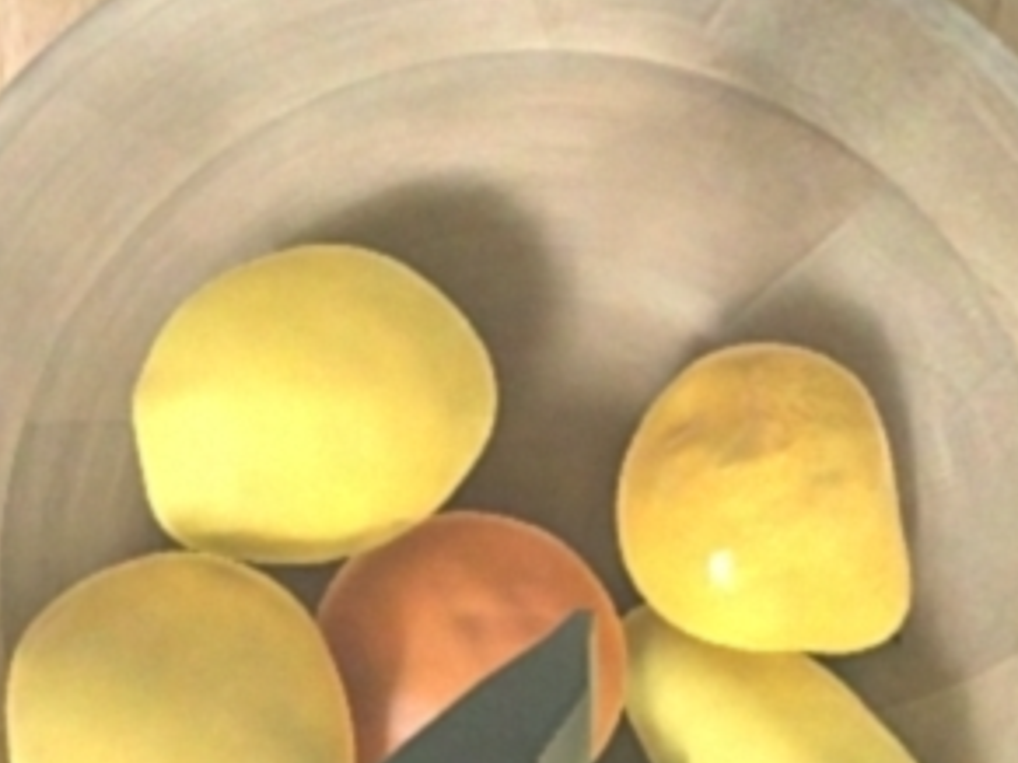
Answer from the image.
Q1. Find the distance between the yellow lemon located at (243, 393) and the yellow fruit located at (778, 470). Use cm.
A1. 10.8 cm.

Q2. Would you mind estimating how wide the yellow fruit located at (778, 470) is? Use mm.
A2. 66 mm.

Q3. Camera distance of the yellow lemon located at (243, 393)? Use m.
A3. 0.161 m.

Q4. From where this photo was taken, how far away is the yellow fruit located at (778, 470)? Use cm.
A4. 19.3 cm.

